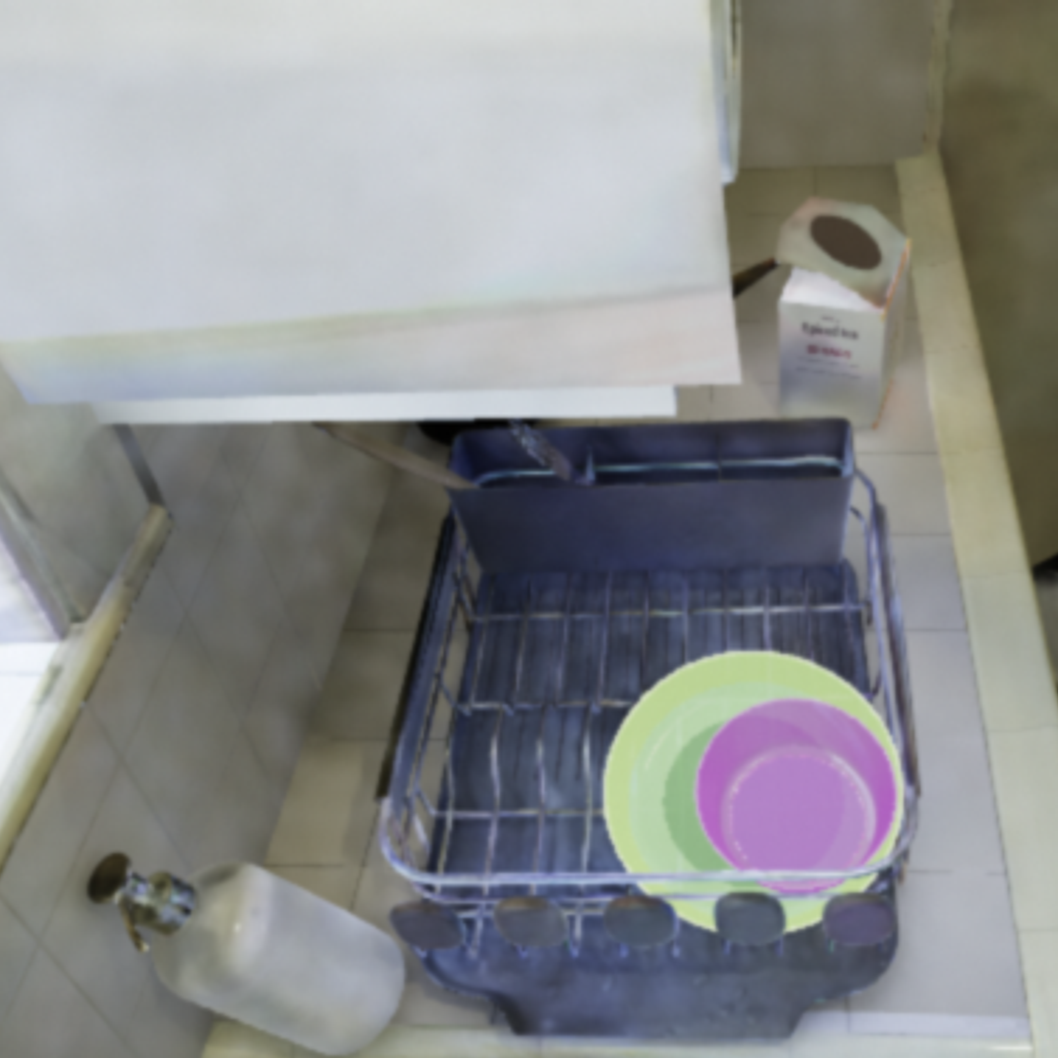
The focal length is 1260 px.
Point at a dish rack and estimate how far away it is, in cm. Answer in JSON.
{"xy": [520, 742], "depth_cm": 91.8}
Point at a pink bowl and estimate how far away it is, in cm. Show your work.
Location: (781, 809)
Edges: (695, 784), (897, 784)
Apparent span = 897 - 695 = 202 px
True span ≈ 12.1 cm
Depth = focal length · true span / apparent span = 1260 · 12.1 / 202 = 75.5 cm
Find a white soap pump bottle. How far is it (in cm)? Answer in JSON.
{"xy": [265, 975], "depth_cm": 69.1}
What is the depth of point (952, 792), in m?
0.885
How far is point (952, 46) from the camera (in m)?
1.448
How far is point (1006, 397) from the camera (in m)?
1.789
